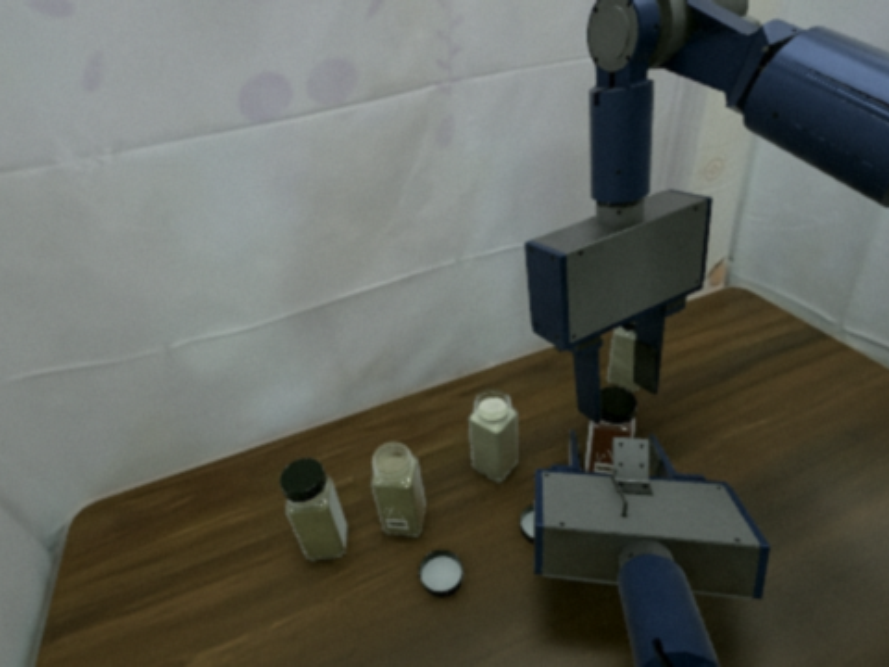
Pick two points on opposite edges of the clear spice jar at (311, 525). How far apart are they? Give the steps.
Real size ≈ 5.0 cm
Edges: (294, 533), (342, 513)
Size in the image = √((342 − 294)² + (533 − 513)²) = 52 px
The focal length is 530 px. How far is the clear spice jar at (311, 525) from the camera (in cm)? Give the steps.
Depth = focal length × real size ÷ size in the image = 530 × 5.0 ÷ 52 = 51.0 cm
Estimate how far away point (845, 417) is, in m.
0.593
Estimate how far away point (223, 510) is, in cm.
59.0
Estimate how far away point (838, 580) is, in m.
0.458
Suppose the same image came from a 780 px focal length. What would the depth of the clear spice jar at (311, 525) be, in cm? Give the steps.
Depth = focal length × real size ÷ size in the image = 780 × 5.0 ÷ 52 = 75.0 cm
